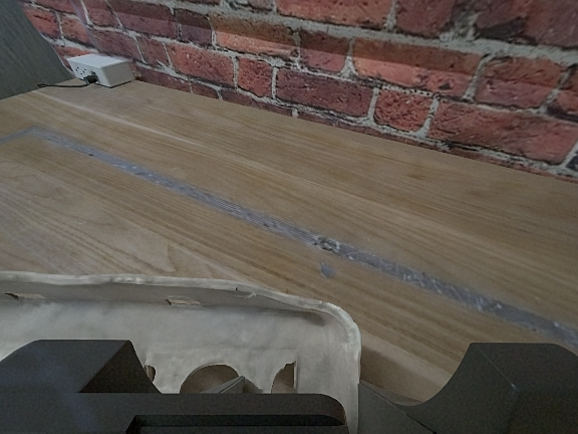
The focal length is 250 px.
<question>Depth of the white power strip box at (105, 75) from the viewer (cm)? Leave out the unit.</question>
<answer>61.8</answer>
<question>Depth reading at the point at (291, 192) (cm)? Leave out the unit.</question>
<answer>34.2</answer>
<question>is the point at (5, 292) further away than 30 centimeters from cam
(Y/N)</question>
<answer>N.</answer>
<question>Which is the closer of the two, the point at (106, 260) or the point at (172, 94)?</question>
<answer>point at (106, 260)</answer>
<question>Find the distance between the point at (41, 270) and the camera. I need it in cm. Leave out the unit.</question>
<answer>27.5</answer>
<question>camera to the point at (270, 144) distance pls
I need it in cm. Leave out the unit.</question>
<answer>43.3</answer>
